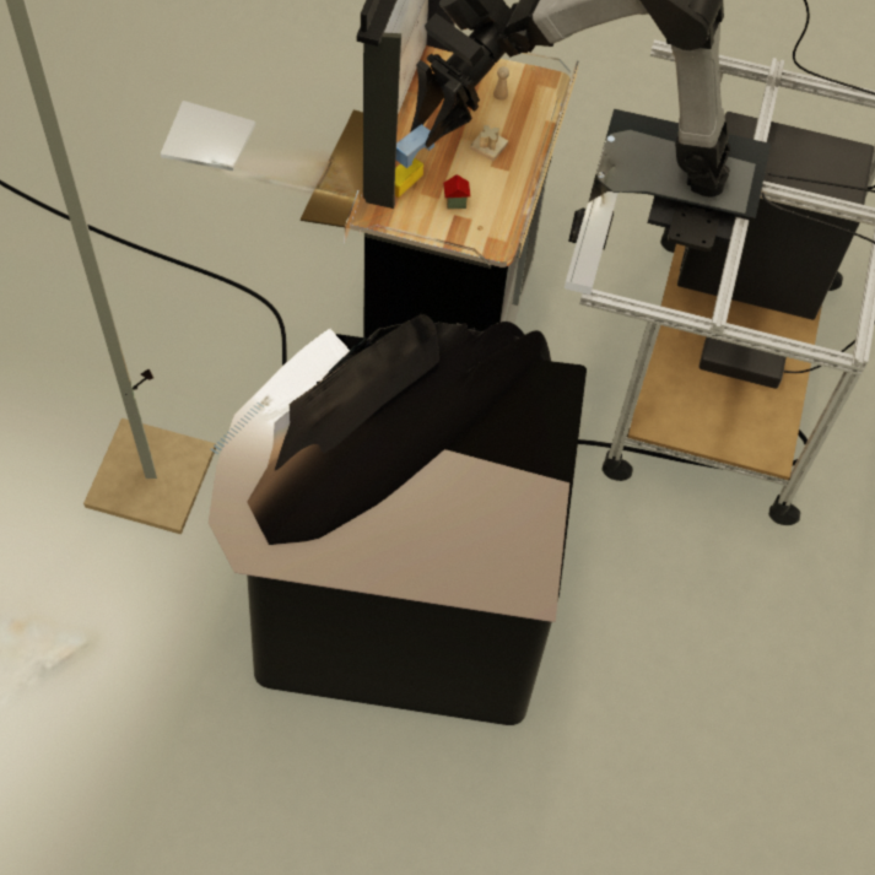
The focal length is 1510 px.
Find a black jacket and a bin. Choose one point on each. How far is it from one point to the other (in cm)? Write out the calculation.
Black jacket: at (335, 443), depth ≈ 212.7 cm
Bin: at (449, 635), depth ≈ 216.0 cm
Difference in the image plane ≈ 31.9 cm
Depth difference = 216.0 − 212.7 = 3.3 cm
Total distance = √(difference in the image plane² + depth difference²) = √(31.9² + 3.3²) = 32.1 cm
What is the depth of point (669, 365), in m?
2.617
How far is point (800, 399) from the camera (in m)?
2.589
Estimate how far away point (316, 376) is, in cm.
221.5
